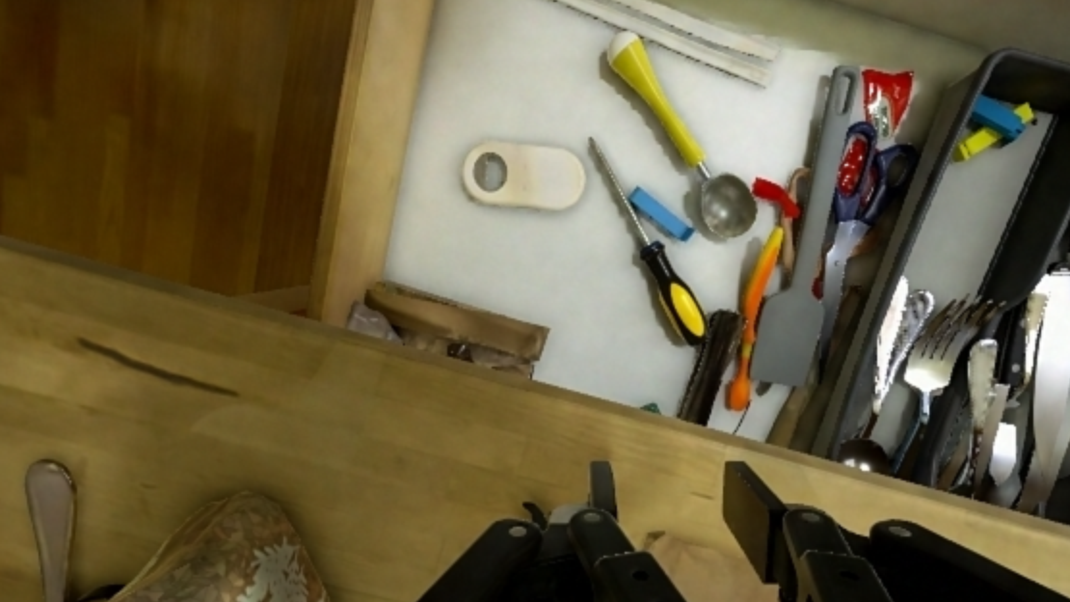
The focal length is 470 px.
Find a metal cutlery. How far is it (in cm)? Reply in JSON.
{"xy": [978, 375], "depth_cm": 39.9}
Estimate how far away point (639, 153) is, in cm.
39.4
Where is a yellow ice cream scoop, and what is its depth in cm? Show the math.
Position in the image: (627, 56)
Edges: (615, 36), (746, 233)
Size in pixels = sqrt((746 - 615)**2 + (233 - 36)**2) = 237 px
Physical size ~ 18.4 cm
Distance from the camera = focal length * physical size / size in pixels = 470 * 18.4 / 237 = 36.5 cm
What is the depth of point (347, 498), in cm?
25.1
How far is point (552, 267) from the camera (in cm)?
41.3
